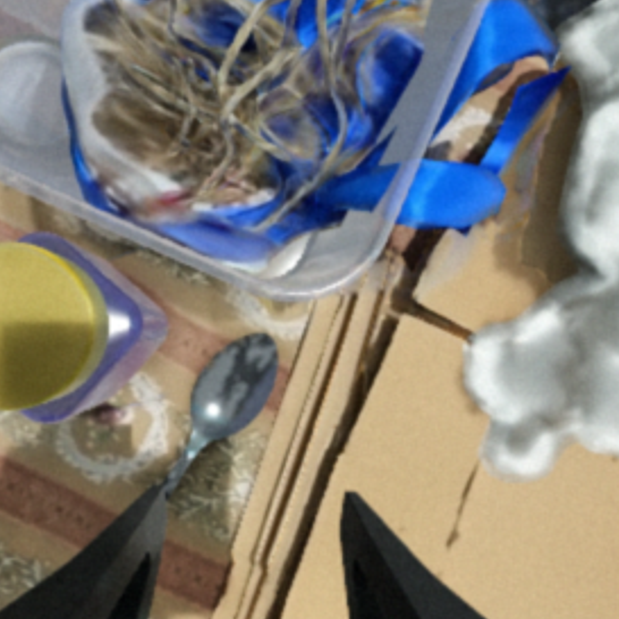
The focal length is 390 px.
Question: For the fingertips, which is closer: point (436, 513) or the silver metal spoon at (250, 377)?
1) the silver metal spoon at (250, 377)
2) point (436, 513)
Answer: 1

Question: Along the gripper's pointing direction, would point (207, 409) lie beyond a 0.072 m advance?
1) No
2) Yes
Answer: 2

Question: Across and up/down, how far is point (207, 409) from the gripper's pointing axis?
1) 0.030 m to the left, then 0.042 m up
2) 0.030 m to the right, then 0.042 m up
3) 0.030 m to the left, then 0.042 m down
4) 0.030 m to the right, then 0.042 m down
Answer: 3

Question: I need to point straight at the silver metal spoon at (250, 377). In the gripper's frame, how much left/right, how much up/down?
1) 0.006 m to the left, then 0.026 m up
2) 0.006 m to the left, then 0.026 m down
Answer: 2

